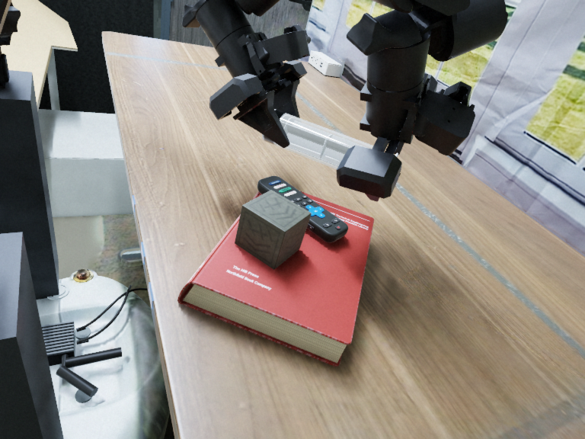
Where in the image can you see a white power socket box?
[317, 57]

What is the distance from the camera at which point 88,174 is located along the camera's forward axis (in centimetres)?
159.8

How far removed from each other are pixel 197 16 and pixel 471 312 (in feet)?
1.685

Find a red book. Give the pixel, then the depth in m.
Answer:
(321, 309), 0.374 m

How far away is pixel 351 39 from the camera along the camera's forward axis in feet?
1.138

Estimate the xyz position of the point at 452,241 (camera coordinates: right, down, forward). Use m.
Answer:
(0.257, 0.035, 0.614)

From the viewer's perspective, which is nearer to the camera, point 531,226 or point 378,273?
point 378,273

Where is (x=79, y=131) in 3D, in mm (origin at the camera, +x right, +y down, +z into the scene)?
(-950, -393, 1706)

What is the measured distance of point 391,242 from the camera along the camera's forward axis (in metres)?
0.568

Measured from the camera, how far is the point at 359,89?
1227mm

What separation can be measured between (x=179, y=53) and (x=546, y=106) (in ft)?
2.999

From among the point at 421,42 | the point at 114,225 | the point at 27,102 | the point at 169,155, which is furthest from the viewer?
the point at 114,225

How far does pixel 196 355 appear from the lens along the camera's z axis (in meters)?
0.343

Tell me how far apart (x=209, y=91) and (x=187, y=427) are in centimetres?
76.3

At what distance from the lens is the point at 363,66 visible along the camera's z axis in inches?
46.83

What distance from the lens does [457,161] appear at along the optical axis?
3.020ft

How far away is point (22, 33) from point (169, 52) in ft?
2.647

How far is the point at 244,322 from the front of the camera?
1.234ft

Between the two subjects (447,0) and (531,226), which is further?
(531,226)

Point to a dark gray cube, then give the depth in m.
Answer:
(270, 230), 0.384 m
